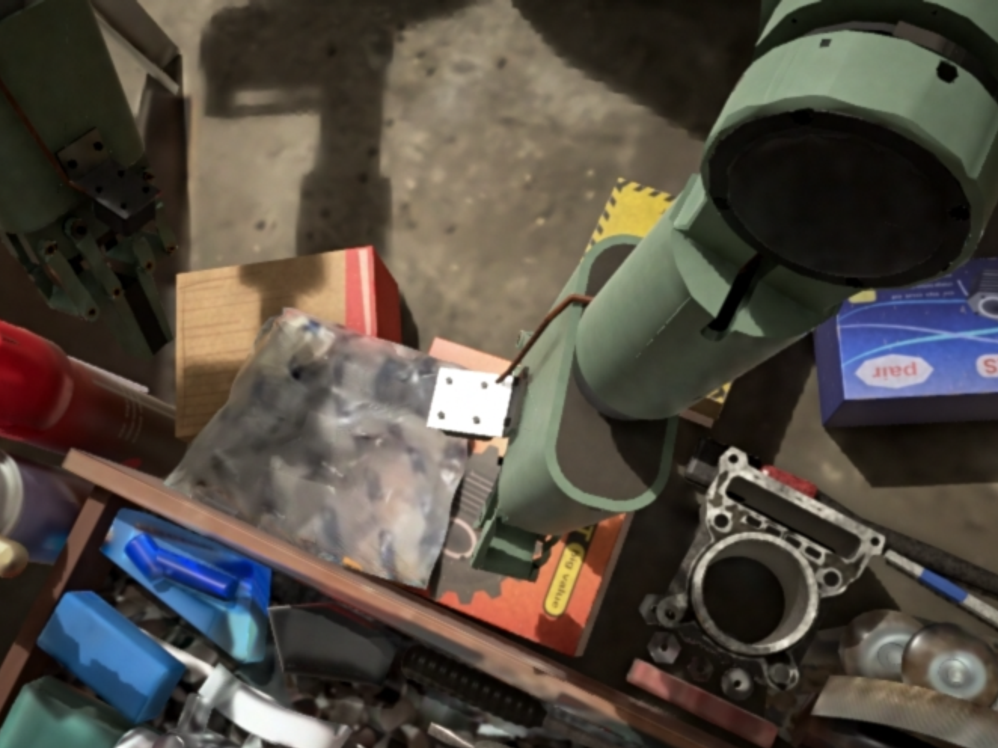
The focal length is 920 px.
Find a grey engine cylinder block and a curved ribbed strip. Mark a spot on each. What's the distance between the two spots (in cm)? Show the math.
Grey engine cylinder block: at (810, 596), depth: about 53.7 cm
Curved ribbed strip: at (840, 700), depth: about 55.5 cm
Gap in the image plane: about 7.1 cm
Depth gap = 55.5 - 53.7 = 1.8 cm
Distance = sqrt(gap in the image plane^2 + depth gap^2) = sqrt(7.1^2 + 1.8^2) = 7.3 cm
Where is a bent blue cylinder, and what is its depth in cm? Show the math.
Pixel: (205, 578)
Edge pixels: (123, 546), (232, 599)
Size in the image = sqrt((232 - 123)^2 + (599 - 546)^2) = 121 px
Actual size: about 7.8 cm
Depth = focal length * actual size / size in the image = 920 * 7.8 / 121 = 59.3 cm
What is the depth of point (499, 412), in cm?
39.2
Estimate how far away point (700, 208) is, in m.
0.205
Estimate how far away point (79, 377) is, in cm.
60.2
